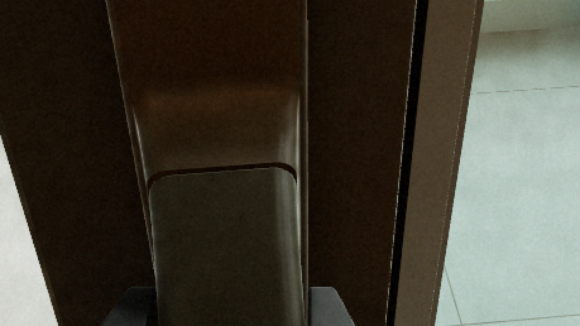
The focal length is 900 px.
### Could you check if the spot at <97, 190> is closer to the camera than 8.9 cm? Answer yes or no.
No

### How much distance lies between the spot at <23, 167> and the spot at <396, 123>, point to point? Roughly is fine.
7 cm

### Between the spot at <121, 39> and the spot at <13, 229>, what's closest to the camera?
The spot at <121, 39>

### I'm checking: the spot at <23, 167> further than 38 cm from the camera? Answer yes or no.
No

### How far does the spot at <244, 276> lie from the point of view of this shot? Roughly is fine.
13 cm

